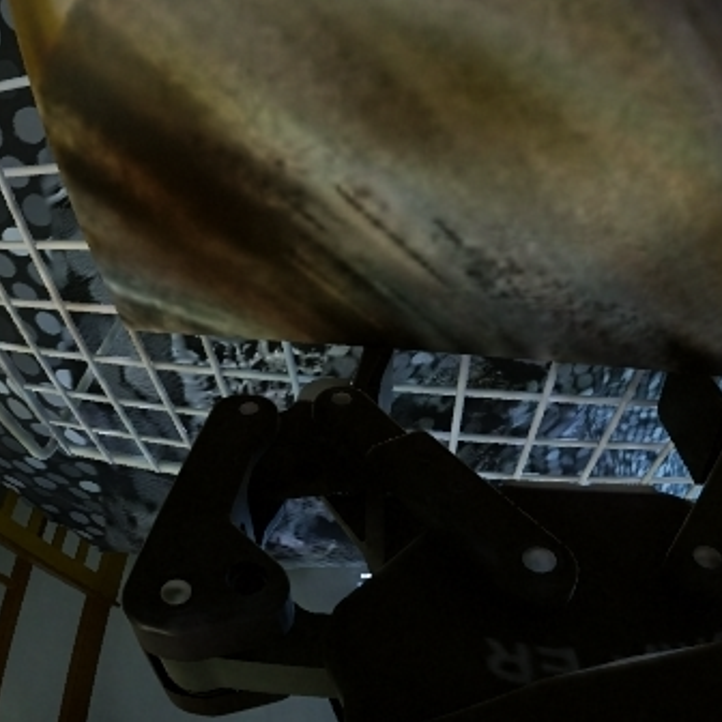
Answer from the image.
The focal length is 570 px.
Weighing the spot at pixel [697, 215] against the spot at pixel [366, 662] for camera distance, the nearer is the spot at pixel [366, 662].
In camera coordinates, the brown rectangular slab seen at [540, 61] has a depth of 8 cm.
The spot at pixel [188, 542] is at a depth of 8 cm.
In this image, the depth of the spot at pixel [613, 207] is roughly 10 cm.
